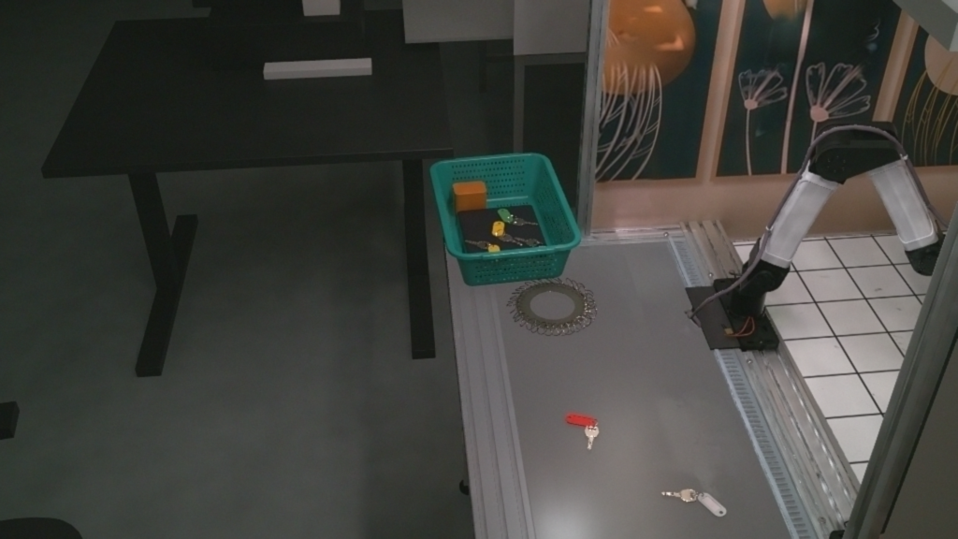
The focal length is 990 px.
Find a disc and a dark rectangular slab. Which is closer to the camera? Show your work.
Disc: at (573, 318), depth ≈ 185.4 cm
Dark rectangular slab: at (478, 227), depth ≈ 205.7 cm
Comparison: 185.4 < 205.7
Answer: disc
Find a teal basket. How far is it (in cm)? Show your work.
Pixel: (535, 186)
Endpoints: (441, 224), (570, 211)
Apparent span = √((570 − 441)² + (224 − 211)²) = 130 px
True span ≈ 25.9 cm
Depth = focal length × true span / apparent span = 990 × 25.9 / 130 = 197.2 cm
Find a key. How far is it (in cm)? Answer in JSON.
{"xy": [684, 493], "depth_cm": 152.7}
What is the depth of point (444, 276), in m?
3.263
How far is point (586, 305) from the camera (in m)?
1.872
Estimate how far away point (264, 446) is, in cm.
266.6
